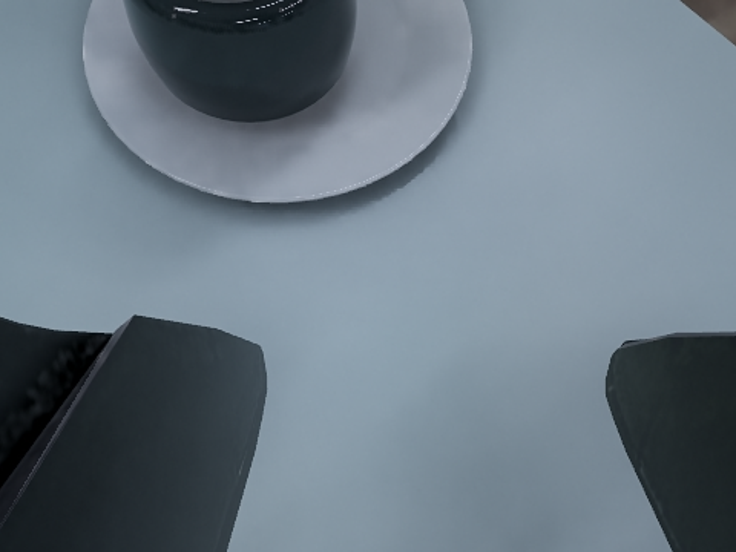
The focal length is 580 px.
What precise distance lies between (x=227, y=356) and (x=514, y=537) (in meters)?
0.11

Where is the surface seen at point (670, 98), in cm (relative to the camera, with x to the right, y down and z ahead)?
(11.3, -6.6, 21.3)

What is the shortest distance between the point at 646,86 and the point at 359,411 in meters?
0.16

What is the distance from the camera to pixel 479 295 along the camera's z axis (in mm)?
184

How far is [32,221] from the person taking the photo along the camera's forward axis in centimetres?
18.8

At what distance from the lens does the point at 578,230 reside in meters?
0.19

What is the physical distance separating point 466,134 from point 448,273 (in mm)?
53

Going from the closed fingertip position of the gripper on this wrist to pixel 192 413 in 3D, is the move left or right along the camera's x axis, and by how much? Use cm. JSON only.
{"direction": "left", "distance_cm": 3.4}

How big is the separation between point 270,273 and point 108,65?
92 mm

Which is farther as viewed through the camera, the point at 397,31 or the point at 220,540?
the point at 397,31

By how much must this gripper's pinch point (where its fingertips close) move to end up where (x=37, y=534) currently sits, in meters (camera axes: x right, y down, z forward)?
(-0.036, 0.008, -0.063)

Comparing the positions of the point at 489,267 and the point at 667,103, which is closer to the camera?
the point at 489,267

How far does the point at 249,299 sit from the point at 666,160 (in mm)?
153

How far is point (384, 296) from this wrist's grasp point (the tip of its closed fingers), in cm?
7.8

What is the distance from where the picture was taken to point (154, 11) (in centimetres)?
15.8

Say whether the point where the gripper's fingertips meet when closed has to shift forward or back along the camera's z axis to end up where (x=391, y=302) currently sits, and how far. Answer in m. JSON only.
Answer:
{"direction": "forward", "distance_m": 0.077}

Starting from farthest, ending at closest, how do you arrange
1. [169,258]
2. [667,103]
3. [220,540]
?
[667,103]
[169,258]
[220,540]

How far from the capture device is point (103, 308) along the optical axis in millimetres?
179

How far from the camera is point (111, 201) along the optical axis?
191mm

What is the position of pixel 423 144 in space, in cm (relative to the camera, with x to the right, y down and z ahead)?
(1.9, -4.3, 19.2)

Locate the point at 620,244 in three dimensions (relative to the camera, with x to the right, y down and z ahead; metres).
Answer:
(0.084, -0.011, 0.192)

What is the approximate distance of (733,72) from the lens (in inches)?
8.58

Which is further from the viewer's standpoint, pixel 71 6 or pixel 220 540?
pixel 71 6

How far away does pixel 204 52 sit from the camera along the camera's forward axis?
6.45 inches

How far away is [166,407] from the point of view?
0.212 ft

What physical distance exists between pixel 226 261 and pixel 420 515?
0.10 meters

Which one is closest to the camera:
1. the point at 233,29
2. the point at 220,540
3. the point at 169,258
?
the point at 220,540
